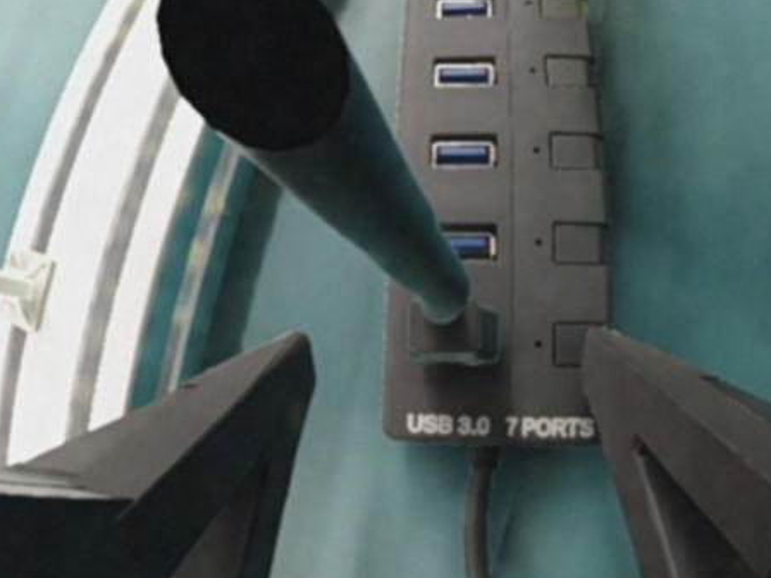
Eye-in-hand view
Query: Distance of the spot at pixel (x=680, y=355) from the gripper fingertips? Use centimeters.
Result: 6.4
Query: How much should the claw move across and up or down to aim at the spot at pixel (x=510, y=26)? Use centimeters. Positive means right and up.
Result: (1.6, 6.5)
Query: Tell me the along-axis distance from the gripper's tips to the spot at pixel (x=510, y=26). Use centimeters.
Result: 5.4
